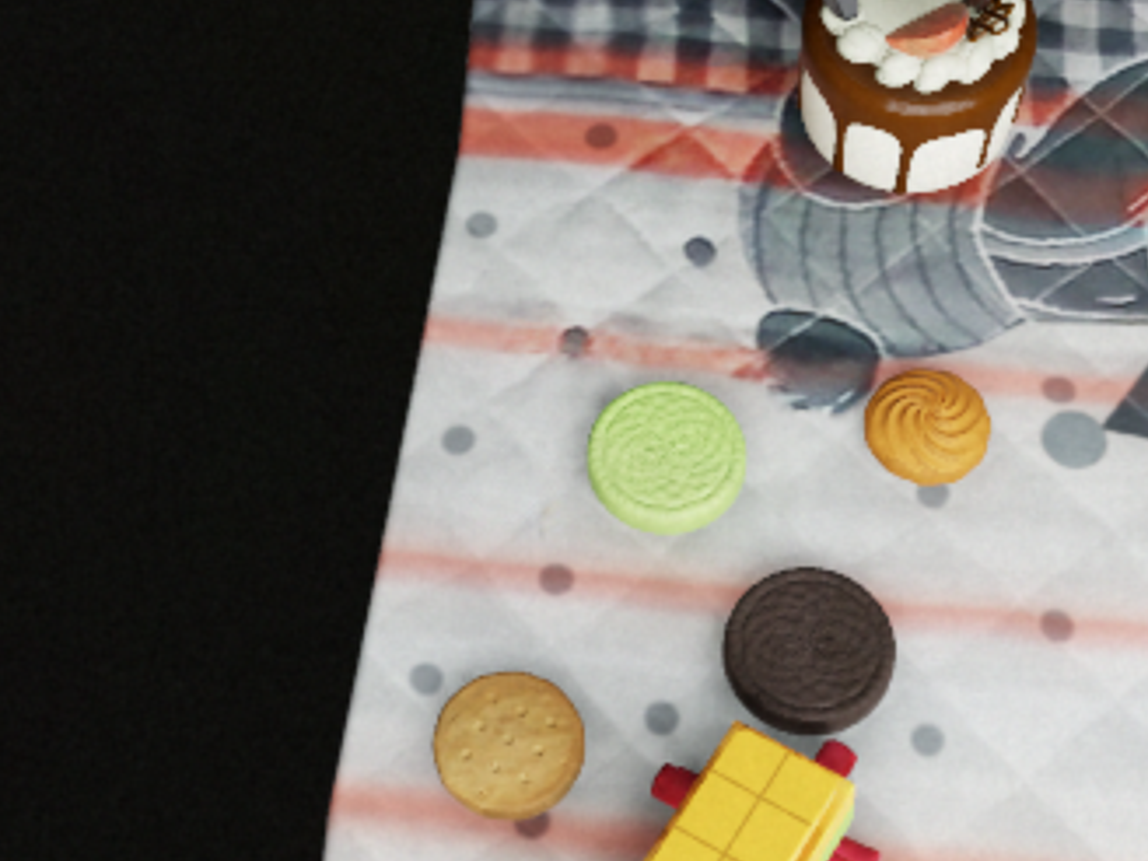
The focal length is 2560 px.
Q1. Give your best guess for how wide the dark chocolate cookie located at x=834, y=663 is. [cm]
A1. 4.3

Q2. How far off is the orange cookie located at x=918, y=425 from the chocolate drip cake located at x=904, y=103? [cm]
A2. 8.6

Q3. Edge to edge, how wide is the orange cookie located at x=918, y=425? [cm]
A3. 3.2

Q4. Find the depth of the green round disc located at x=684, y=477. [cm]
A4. 65.8

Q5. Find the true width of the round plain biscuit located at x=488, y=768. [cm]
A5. 3.7

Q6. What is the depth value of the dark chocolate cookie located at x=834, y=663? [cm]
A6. 63.1

